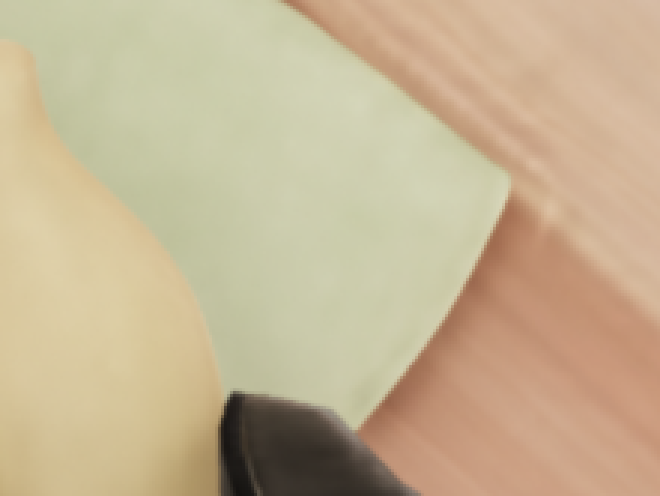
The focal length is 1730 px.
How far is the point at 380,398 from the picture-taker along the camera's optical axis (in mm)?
243

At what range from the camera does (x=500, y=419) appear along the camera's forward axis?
25.2 cm

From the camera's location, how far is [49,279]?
0.559 feet

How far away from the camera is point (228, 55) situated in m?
0.228

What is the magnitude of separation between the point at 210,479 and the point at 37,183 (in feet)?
0.118

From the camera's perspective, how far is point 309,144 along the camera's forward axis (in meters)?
0.233

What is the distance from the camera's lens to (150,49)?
22.7 cm

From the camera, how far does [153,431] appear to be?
17.3cm

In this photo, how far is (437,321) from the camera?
0.241 meters

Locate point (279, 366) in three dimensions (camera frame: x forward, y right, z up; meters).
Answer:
(0.241, -0.007, -0.016)

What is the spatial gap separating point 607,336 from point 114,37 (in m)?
0.082

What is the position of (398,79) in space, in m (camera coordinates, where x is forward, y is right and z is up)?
(0.237, 0.009, 0.023)

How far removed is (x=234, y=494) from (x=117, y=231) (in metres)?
0.030

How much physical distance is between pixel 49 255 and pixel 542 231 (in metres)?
0.094

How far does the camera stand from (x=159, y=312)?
0.576ft

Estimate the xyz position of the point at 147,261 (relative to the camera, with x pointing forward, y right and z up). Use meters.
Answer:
(0.177, -0.019, -0.001)

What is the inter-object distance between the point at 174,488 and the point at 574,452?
0.309 ft
